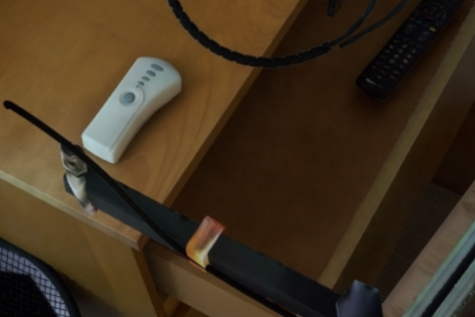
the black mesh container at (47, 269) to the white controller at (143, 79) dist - 0.36 meters
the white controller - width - 0.05 meters
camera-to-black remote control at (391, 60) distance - 1.48 meters
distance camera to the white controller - 1.25 meters
